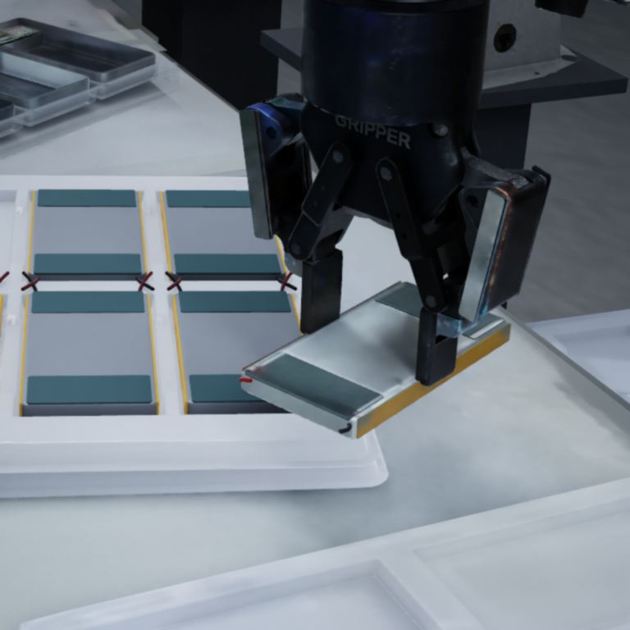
Please determine how far apart the spot at [599, 80] and the clear plastic tray at [162, 73] are. Use a full sentence.
Measured point to point, the spot at [599, 80] and the clear plastic tray at [162, 73] are 0.339 meters apart.
Could you estimate how far the clear plastic tray at [162, 73] is from the camera? Use a full sentence.
The depth of the clear plastic tray at [162, 73] is 1.248 meters.
Compute the depth of the spot at [281, 306] in camera coordinates. Use a full sentence.
The spot at [281, 306] has a depth from the camera of 0.868 meters.
How far does the camera sit from the spot at [473, 272]? Use a full sentence.
The spot at [473, 272] appears at a camera distance of 0.669 meters.
From this vantage point, how far off is the spot at [568, 508]? Use a full sentence.
The distance between the lens and the spot at [568, 508] is 0.740 meters.
Find the difference in distance from the camera, the spot at [599, 80] versus the spot at [182, 333]. Use a full sentence.
The additional distance from the camera to the spot at [599, 80], beyond the spot at [182, 333], is 0.461 meters.
Camera distance of the spot at [276, 612]? Use a full sentence.
The z-distance from the camera to the spot at [276, 612] is 0.671 meters.
Along the viewing direction, how far away is the spot at [276, 216]? Use a full sentence.
The distance between the lens and the spot at [276, 216] is 0.734 meters.
